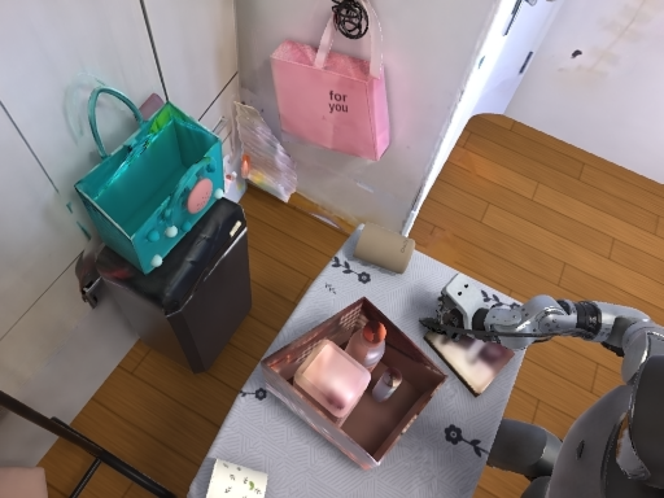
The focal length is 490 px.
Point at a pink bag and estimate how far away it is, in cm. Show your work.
Location: (348, 113)
Edge pixels: (275, 88), (384, 78)
Span in pixels = √((384 − 275)² + (88 − 78)²) = 109 px
True span ≈ 31.4 cm
Distance from the camera = focal length × true span ÷ span in pixels = 490 × 31.4 ÷ 109 = 141.2 cm
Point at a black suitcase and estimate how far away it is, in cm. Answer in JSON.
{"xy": [186, 300], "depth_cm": 112.9}
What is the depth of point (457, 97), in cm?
123.6
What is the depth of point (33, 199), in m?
0.929
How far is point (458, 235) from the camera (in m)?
1.988
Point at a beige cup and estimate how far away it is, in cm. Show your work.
Location: (397, 253)
Edge pixels: (359, 238), (410, 259)
Span in pixels = √((410 − 359)² + (259 − 238)²) = 55 px
True span ≈ 10.6 cm
Distance from the camera = focal length × true span ÷ span in pixels = 490 × 10.6 ÷ 55 = 94.4 cm
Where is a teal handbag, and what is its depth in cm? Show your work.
Location: (170, 145)
Edge pixels: (93, 223), (183, 111)
Span in pixels = √((183 − 93)² + (223 − 111)²) = 144 px
True span ≈ 31.4 cm
Distance from the camera = focal length × true span ÷ span in pixels = 490 × 31.4 ÷ 144 = 106.8 cm
